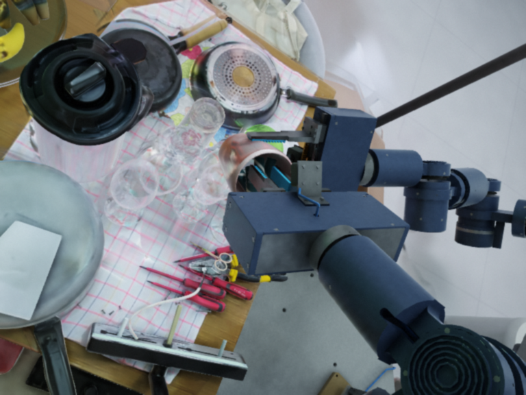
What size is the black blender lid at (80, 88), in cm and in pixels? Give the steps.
Real size ≈ 14.5 cm
Edges: (75, 143), (86, 33)
Size in pixels = √((86 - 75)² + (143 - 33)²) = 111 px
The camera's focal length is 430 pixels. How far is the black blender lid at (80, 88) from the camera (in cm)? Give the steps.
Depth = focal length · real size / size in pixels = 430 · 14.5 / 111 = 56.2 cm
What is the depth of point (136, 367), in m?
0.734
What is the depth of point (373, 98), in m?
2.121
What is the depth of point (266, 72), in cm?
91.8
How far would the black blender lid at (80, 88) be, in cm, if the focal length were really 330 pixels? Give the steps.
Depth = focal length · real size / size in pixels = 330 · 14.5 / 111 = 43.1 cm
